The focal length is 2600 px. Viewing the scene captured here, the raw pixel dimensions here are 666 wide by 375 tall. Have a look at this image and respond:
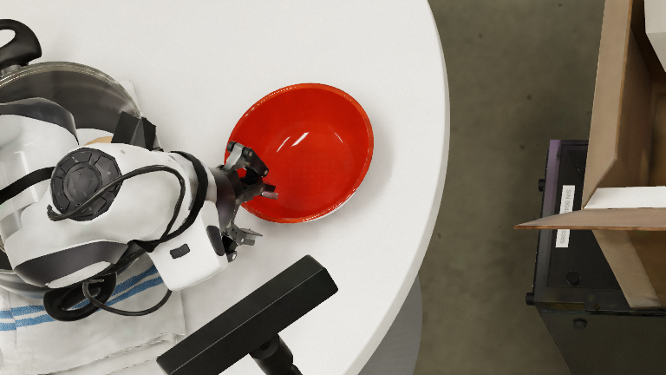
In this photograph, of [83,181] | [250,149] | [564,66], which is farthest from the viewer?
[564,66]

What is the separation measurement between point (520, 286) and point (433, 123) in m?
0.711

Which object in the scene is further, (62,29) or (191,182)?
(62,29)

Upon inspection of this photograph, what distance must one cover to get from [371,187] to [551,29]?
2.958 feet

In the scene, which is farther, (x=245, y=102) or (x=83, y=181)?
(x=245, y=102)

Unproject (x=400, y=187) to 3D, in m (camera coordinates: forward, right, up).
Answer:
(2.710, 0.070, 0.000)

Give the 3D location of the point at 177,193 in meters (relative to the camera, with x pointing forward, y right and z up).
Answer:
(2.447, -0.147, -0.005)

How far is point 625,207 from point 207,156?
479 mm

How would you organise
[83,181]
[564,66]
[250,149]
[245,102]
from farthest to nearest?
[564,66] > [245,102] > [250,149] > [83,181]

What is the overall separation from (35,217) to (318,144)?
17.25 inches

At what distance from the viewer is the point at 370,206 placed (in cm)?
271.1

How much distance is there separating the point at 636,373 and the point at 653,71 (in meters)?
0.365

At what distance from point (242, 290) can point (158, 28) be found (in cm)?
34.6

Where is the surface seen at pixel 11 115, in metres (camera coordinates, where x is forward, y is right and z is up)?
(2.424, -0.300, 0.068)

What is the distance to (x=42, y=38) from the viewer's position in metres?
2.923

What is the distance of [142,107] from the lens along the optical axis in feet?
9.333

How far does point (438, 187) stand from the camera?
2.705 m

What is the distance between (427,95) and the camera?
2.748 meters

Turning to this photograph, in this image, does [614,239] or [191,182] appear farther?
[614,239]

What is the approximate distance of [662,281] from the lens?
8.975 feet

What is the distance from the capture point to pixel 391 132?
2741 millimetres

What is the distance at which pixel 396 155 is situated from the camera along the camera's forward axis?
8.948 feet

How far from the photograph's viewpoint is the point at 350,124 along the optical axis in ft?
8.958
